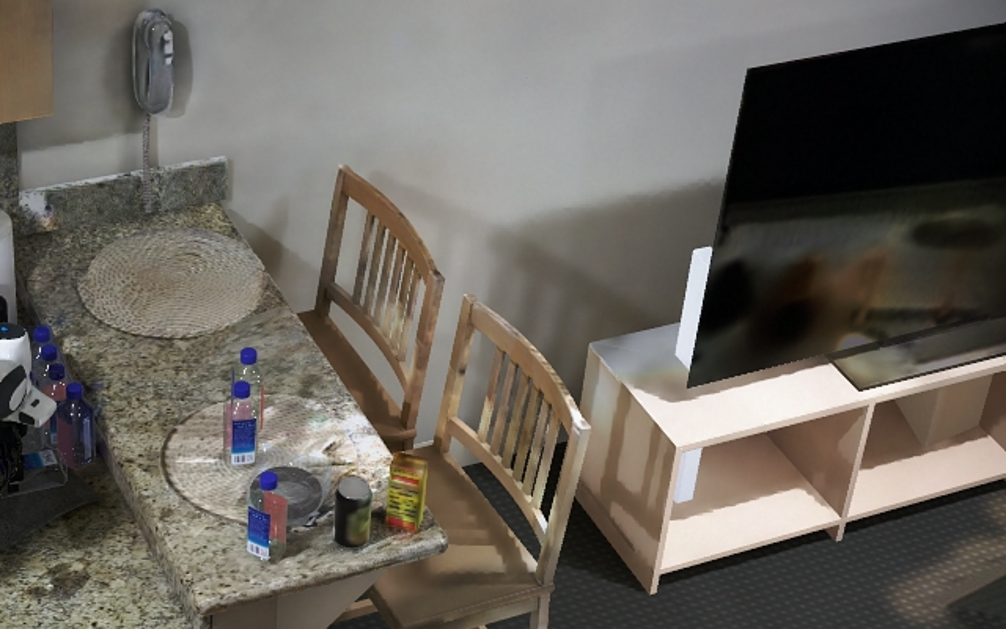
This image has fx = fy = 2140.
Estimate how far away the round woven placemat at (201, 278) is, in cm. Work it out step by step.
True size ~ 36.8 cm
Edge pixels: (88, 278), (266, 278)
Size in pixels = 266 - 88 = 178 px
Distance from the camera = focal length * true size / size in pixels = 2140 * 36.8 / 178 = 442.4 cm
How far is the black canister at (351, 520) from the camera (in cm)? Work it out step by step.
True size ~ 13.0 cm
Edge pixels: (350, 548), (355, 476)
Size in pixels = sqrt((355 - 350)**2 + (548 - 476)**2) = 72 px
Distance from the camera = focal length * true size / size in pixels = 2140 * 13.0 / 72 = 386.4 cm
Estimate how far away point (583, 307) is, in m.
5.440
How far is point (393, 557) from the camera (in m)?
3.836
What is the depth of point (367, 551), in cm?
383.1
